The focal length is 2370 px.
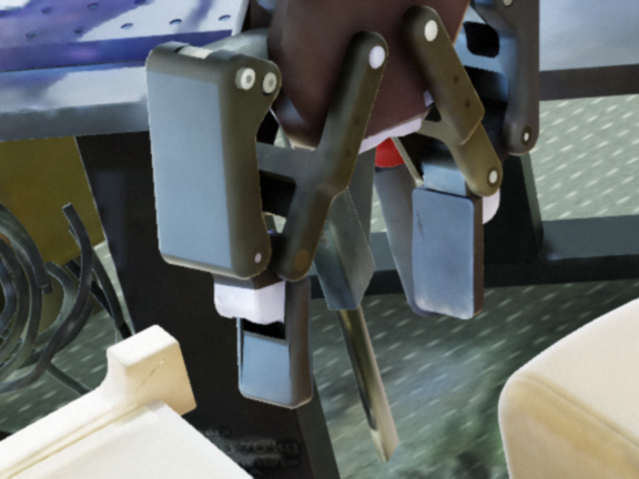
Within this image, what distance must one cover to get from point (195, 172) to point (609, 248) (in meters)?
1.589

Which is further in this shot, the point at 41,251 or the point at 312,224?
the point at 41,251

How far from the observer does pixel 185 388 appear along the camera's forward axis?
1.008 m

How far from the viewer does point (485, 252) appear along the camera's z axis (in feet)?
7.113

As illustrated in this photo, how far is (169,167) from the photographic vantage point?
1.975 feet

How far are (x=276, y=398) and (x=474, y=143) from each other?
0.313 feet

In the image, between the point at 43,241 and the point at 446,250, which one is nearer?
the point at 446,250

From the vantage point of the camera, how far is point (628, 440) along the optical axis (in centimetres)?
89.5

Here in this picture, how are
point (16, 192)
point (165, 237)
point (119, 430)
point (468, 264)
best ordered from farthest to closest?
1. point (16, 192)
2. point (119, 430)
3. point (468, 264)
4. point (165, 237)

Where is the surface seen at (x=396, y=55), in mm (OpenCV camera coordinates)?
(21, -50, 640)

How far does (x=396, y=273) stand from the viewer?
7.226ft

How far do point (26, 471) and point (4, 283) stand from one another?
0.912 feet

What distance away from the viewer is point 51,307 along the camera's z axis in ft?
7.615

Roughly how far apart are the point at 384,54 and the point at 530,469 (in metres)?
0.374

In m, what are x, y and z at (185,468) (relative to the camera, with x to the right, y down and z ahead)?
(-0.054, 0.092, 0.954)

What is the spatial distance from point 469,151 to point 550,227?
1547mm

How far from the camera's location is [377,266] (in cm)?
221.1

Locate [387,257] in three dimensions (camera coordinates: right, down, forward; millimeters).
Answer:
(64, 17, 2221)

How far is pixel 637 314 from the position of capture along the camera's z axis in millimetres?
961

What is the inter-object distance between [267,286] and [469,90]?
8.6 centimetres

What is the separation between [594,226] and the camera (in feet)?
7.200

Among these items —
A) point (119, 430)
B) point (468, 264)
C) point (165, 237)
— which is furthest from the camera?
point (119, 430)

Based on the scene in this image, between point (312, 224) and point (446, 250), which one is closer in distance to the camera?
point (312, 224)
